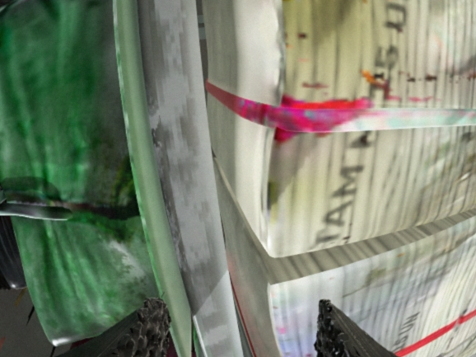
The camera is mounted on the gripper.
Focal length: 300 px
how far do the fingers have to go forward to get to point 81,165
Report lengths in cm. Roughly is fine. 5 centimeters.
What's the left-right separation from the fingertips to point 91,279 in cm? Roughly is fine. Left: 8 centimeters.
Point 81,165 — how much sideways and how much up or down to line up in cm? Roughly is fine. Left: 8 centimeters, up: 4 centimeters.
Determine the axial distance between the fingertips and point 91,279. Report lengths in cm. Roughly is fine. 4 centimeters.
